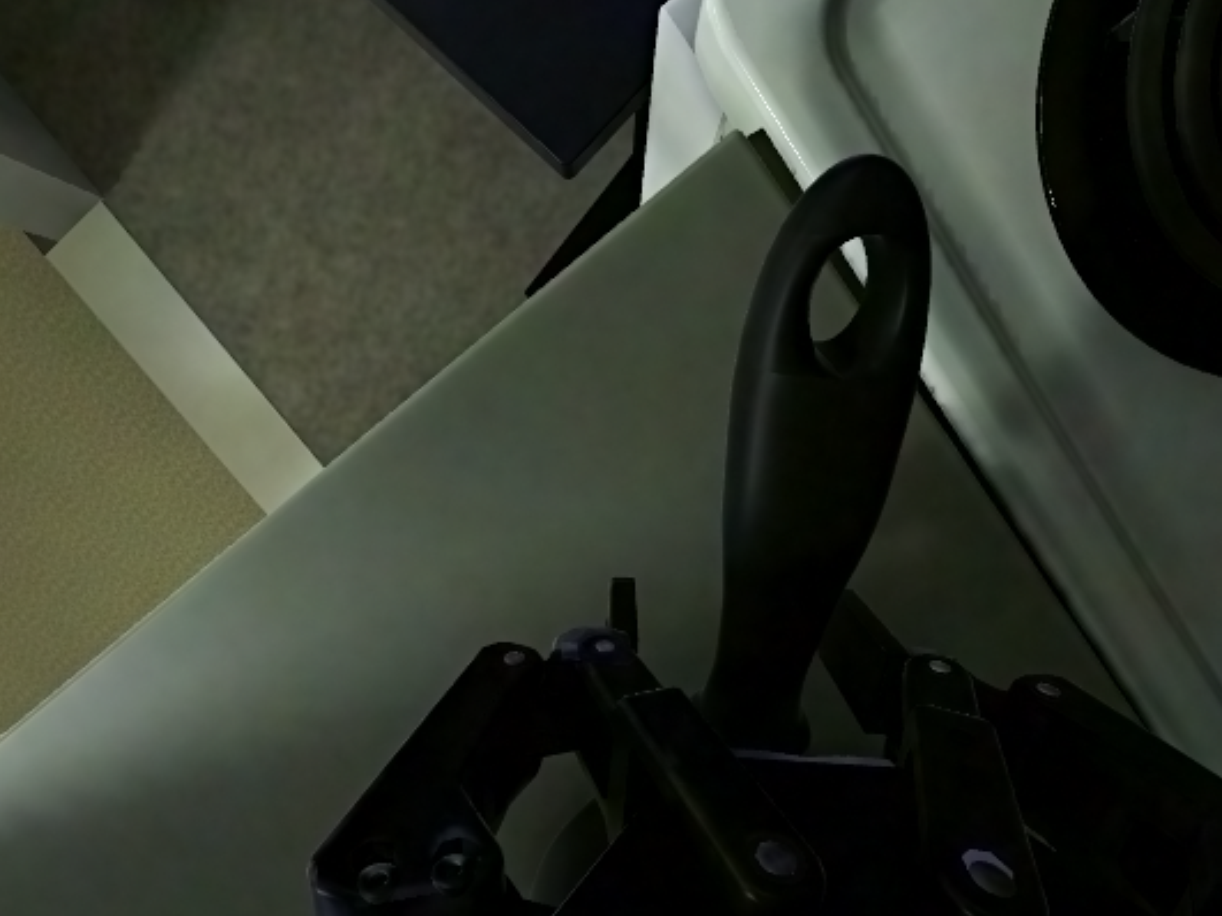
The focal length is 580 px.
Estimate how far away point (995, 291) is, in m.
0.19
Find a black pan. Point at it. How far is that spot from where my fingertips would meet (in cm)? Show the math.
Where the fingertips would meet: pixel (726, 606), depth ≈ 17.1 cm
Black pan: pixel (783, 431), depth ≈ 10.1 cm
Ahead = object depth − fingertip depth = 10.1 − 17.1 = -7.0 cm
Right of the fingertips ≈ -0.5 cm
Down from the fingertips ≈ -3.9 cm
Total distance = √(ahead² + right² + down²) = √((-7.0)² + (-0.5)² + (-3.9)²) = 8.0 cm
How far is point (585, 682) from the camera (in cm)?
11.5
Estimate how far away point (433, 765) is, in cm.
8.8
